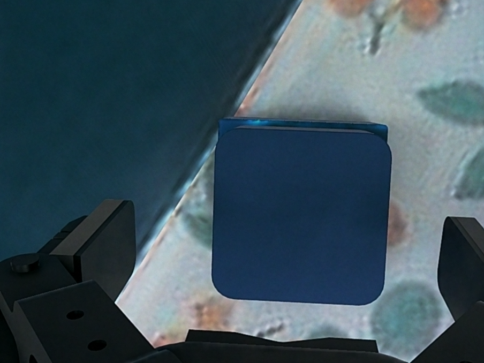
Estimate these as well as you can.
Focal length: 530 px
The planar move that aligns the end effector with point column 278, row 239 is 0.3 centimeters to the left and 1.1 centimeters down.
From the fingertips, the nearer of point column 44, row 9 and point column 314, row 209 is point column 314, row 209.
To be in line with the blue box near column 311, row 213, the fingertips should slide 0.8 centimeters to the right.
